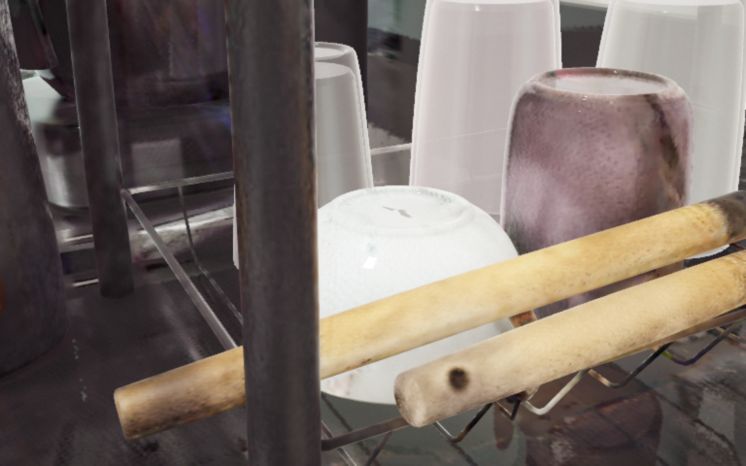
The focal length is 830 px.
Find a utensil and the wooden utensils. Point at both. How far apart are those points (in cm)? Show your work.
Utensil: at (426, 311), depth: about 23.0 cm
Wooden utensils: at (569, 350), depth: about 21.7 cm
Gap in the image plane: about 3.8 cm
Depth gap = 23.0 - 21.7 = 1.3 cm
Total distance = sqrt(gap in the image plane^2 + depth gap^2) = sqrt(3.8^2 + 1.3^2) = 4.0 cm
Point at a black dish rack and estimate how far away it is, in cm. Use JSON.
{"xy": [268, 211], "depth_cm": 16.0}
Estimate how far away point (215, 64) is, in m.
0.480
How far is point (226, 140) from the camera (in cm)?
49.5
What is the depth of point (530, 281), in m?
0.241
